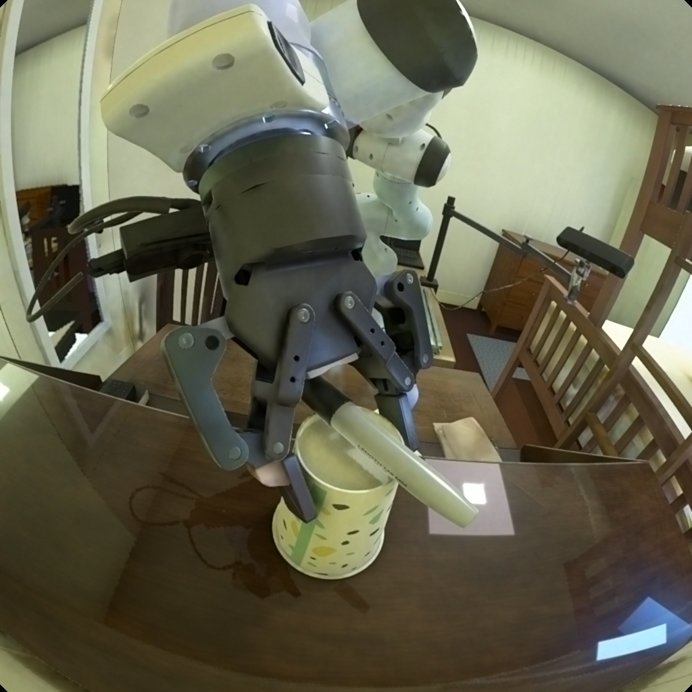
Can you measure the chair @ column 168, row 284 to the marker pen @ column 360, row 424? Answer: About 123.9 cm
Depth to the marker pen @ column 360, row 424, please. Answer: About 16.1 cm
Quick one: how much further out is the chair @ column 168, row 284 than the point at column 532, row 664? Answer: About 101.2 cm
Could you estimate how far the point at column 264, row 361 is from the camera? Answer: About 14.6 cm
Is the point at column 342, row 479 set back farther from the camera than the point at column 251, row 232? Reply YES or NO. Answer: YES
